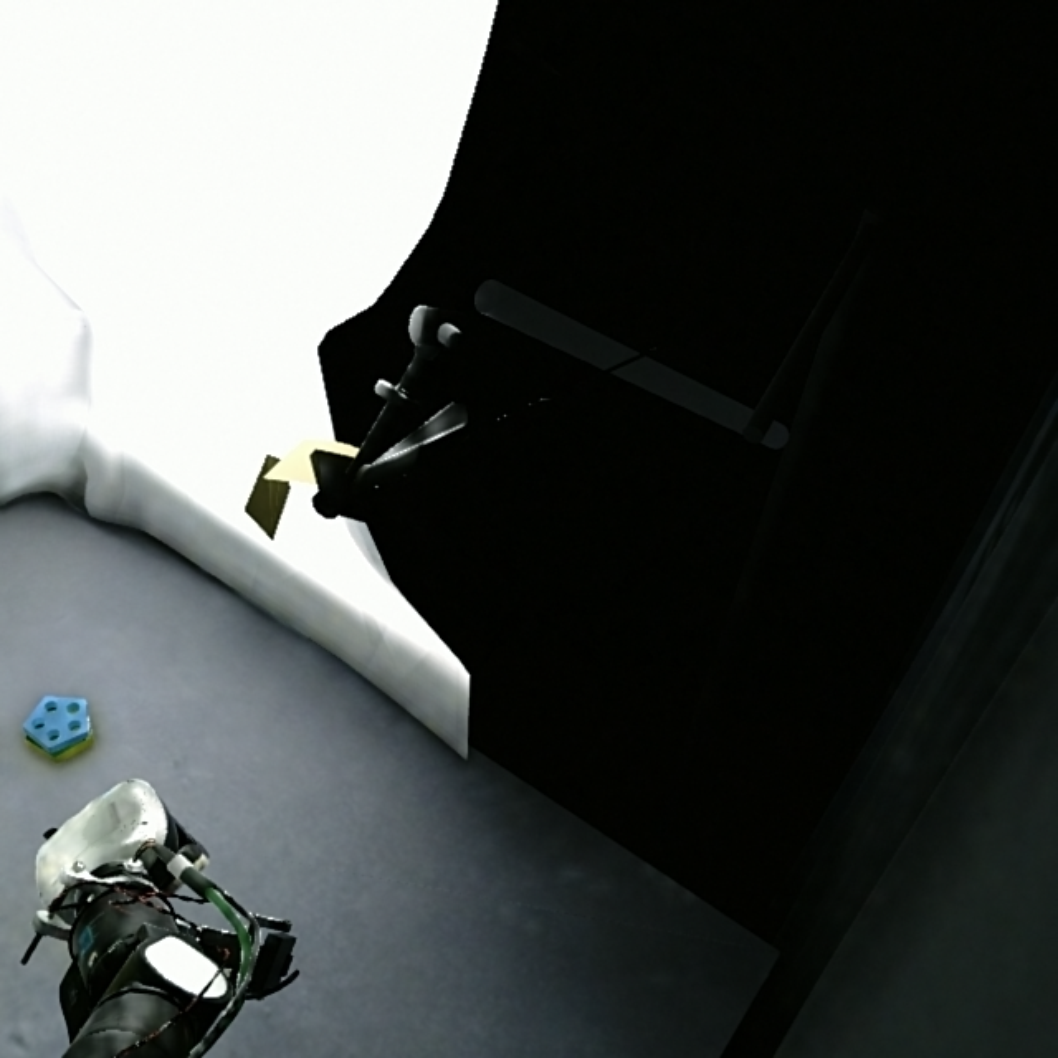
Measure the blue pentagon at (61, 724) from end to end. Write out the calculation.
Physical size ≈ 5.3 cm
Endpoints: (23, 724), (88, 724)
Apparent size = 88 - 23 = 65 px
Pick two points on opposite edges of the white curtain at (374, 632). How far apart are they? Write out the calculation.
Physical size ≈ 23.4 cm
Endpoints: (286, 530), (467, 739)
Apparent size = sqrt((467 - 286)^2 + (739 - 530)^2) = 276 px
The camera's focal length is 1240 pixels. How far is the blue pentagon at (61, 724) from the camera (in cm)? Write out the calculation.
Distance = focal length * physical size / apparent size = 1240 * 5.3 / 65 = 101.1 cm
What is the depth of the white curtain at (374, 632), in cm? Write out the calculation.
Distance = focal length * physical size / apparent size = 1240 * 23.4 / 276 = 105.1 cm
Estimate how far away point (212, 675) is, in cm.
110.8
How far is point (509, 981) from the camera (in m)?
0.944
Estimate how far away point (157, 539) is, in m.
1.211
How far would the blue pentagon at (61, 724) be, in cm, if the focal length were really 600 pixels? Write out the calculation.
Distance = focal length * physical size / apparent size = 600 * 5.3 / 65 = 48.9 cm
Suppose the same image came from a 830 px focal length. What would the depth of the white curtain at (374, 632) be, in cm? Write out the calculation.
Distance = focal length * physical size / apparent size = 830 * 23.4 / 276 = 70.4 cm
